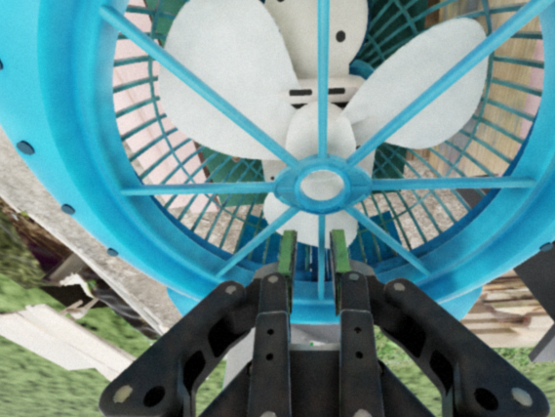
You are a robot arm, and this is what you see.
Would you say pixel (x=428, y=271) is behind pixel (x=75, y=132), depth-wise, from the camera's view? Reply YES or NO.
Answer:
YES
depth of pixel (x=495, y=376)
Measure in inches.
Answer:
About 2.8 inches
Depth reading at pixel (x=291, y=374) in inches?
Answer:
About 3.3 inches
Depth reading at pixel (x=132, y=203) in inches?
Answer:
About 5.9 inches
